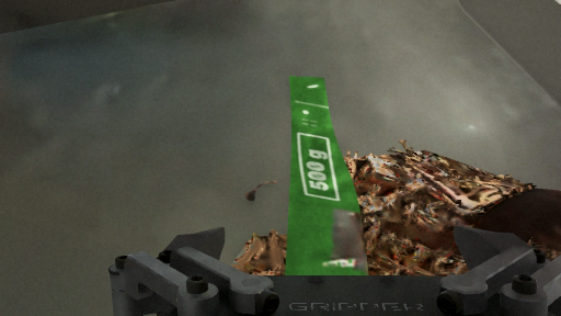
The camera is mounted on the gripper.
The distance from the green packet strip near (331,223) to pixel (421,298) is 184 mm.
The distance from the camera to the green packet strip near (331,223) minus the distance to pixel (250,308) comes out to 191 mm.
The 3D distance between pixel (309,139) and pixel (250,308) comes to 269 mm.
